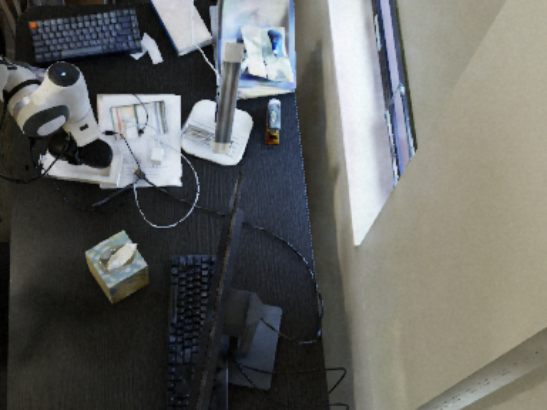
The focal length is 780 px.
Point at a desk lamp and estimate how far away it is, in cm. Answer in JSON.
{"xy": [227, 117], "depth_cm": 195.3}
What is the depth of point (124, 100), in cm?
218.4
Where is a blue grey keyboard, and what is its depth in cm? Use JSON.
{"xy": [70, 41], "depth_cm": 220.7}
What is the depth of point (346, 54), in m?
2.211
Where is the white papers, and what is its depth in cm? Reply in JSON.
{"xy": [144, 147], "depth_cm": 214.7}
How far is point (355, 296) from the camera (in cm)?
206.5
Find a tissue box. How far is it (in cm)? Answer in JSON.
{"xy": [126, 276], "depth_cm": 188.8}
